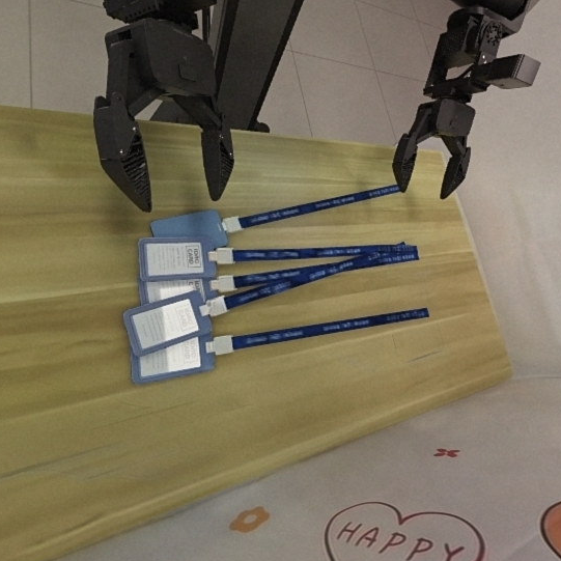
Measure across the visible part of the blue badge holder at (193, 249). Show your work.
True size ≈ 6.8 cm
Edge pixels: (176, 237), (177, 279)
Size in pixels = √((177 − 176)² + (279 − 237)²) = 42 px
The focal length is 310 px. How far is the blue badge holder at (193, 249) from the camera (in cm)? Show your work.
Depth = focal length × true size / size in pixels = 310 × 6.8 / 42 = 50.2 cm
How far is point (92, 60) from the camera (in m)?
1.30
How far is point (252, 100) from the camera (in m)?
0.81
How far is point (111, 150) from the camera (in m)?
0.26
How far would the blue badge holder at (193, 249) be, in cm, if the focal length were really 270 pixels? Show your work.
Depth = focal length × true size / size in pixels = 270 × 6.8 / 42 = 43.7 cm
